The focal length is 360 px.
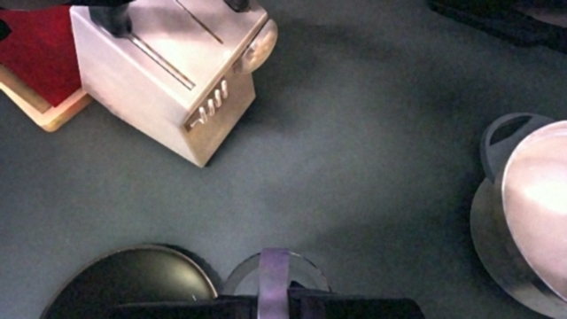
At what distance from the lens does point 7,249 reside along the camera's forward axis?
252 mm

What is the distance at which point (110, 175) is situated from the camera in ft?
0.893

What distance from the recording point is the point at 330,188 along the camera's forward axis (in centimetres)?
26.4

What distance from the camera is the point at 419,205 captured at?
0.846 feet

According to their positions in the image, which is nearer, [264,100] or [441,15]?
[264,100]

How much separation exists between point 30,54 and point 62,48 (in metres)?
0.021

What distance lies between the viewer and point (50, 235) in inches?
10.04

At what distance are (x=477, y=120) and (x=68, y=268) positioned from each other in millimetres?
318

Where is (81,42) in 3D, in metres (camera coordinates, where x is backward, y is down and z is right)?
(-0.181, -0.058, -0.101)

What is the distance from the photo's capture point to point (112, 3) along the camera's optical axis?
1.5cm

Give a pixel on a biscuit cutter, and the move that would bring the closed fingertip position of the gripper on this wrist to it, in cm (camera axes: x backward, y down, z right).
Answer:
[277, 276], offset (0.9, -1.2, 0.2)

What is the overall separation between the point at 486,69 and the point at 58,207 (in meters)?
0.353

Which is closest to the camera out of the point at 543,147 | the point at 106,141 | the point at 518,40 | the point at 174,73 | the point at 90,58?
the point at 174,73

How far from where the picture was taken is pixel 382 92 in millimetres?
296

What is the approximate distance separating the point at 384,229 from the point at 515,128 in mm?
134

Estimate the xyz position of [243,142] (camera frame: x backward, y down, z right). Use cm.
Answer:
(-28.1, -1.3, -3.1)

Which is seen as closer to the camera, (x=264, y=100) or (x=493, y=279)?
(x=493, y=279)

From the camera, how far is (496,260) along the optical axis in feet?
0.703
